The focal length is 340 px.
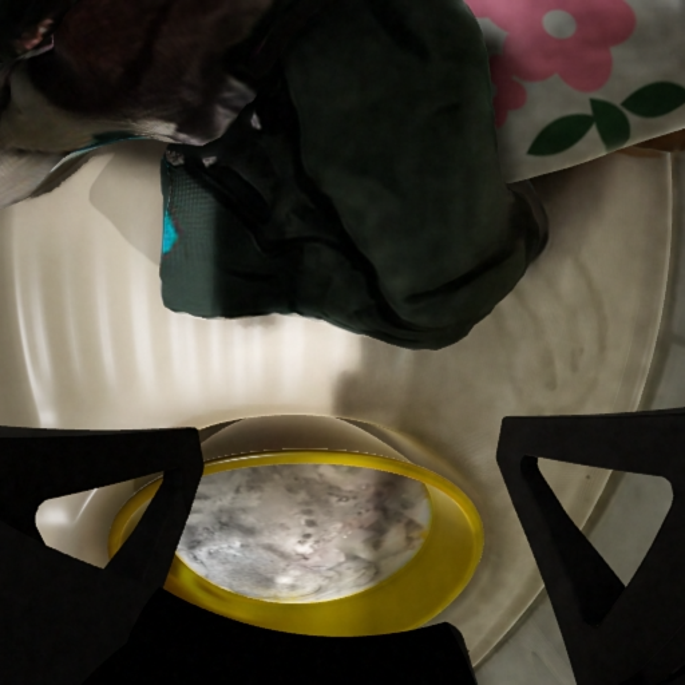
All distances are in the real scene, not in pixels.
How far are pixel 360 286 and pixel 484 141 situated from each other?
0.237 ft

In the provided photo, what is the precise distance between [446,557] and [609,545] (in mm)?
165

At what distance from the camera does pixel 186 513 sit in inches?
2.97

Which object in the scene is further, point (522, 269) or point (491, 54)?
point (522, 269)

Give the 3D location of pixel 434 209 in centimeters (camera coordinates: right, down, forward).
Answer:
(2.8, -4.0, 9.4)

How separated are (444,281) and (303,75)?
8.4 centimetres

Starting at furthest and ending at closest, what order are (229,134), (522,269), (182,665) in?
(522,269) > (229,134) > (182,665)

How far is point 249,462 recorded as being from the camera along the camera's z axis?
17.7cm

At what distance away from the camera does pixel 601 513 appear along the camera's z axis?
197 mm

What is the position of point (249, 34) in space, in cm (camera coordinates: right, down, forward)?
(-2.9, -9.7, 7.1)

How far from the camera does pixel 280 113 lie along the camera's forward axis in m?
0.10

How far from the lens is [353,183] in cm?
9.6

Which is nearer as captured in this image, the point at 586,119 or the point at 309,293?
the point at 586,119

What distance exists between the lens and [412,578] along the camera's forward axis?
314mm

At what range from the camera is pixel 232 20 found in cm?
6.2

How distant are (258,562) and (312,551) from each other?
2.41 inches

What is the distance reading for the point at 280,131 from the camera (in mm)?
103
